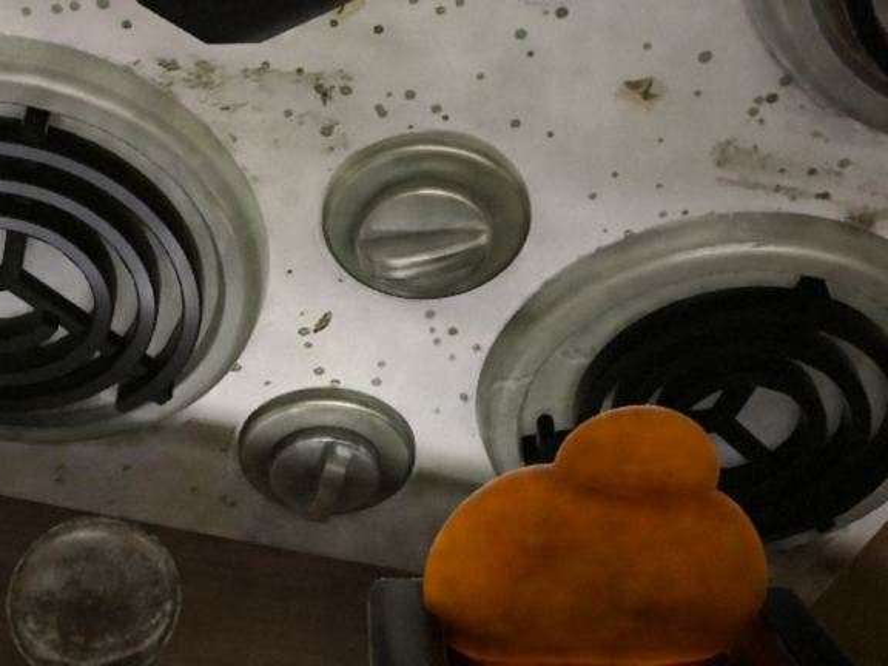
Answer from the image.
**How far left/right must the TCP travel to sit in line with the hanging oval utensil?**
Left: 8.9 centimeters.

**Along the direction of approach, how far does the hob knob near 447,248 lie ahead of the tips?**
19.2 centimeters.

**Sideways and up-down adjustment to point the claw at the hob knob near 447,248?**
Left: 0.2 centimeters, up: 1.5 centimeters.

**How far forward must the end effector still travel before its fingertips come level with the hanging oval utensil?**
18.1 centimeters.

